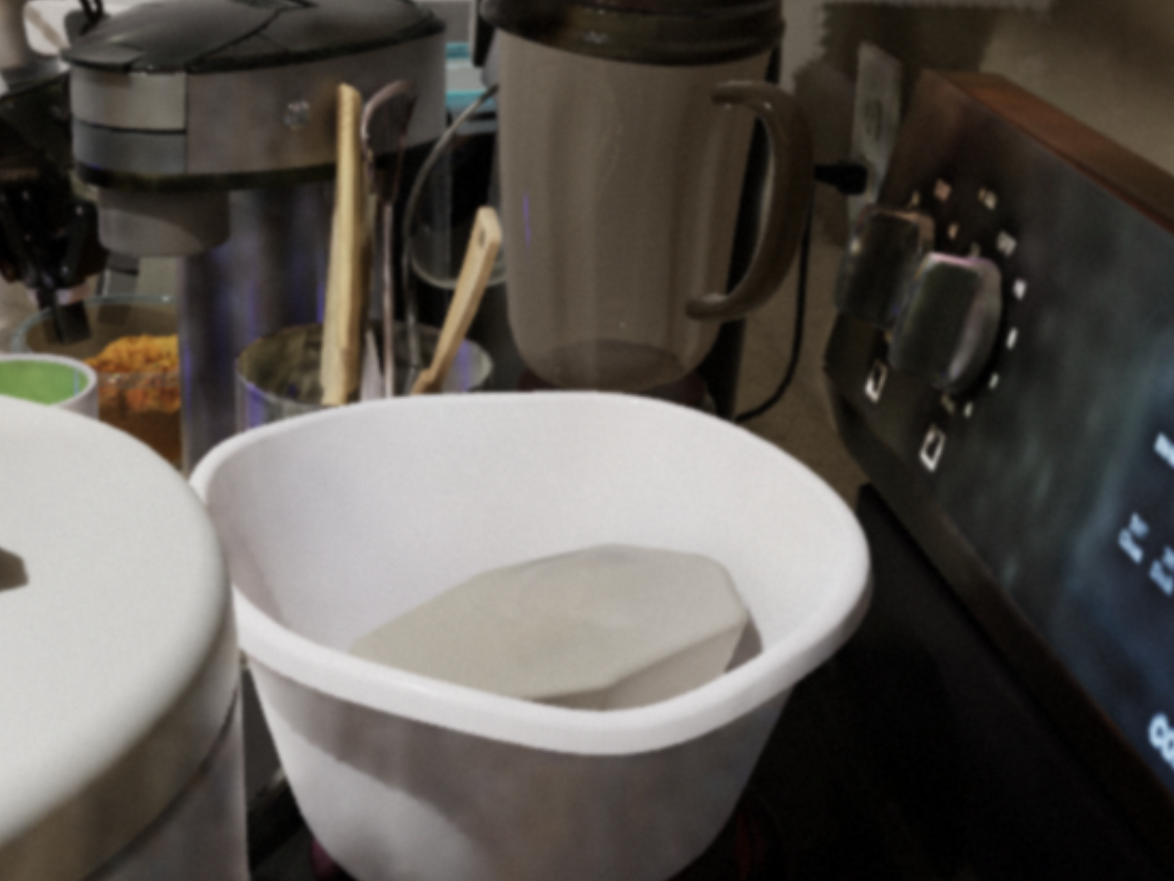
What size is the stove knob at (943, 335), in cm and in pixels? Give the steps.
Real size ≈ 5.0 cm
Opposite edges: (928, 381), (970, 256)
Size in pixels = √((970 - 928)² + (381 - 256)²) = 132 px
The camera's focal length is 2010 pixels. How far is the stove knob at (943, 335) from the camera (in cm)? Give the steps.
Distance = focal length × real size / size in pixels = 2010 × 5.0 / 132 = 76.1 cm
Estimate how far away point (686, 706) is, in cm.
65.6
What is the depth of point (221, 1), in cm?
103.5
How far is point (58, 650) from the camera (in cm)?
43.9
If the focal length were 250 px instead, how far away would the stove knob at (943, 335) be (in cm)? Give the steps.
Distance = focal length × real size / size in pixels = 250 × 5.0 / 132 = 9.5 cm
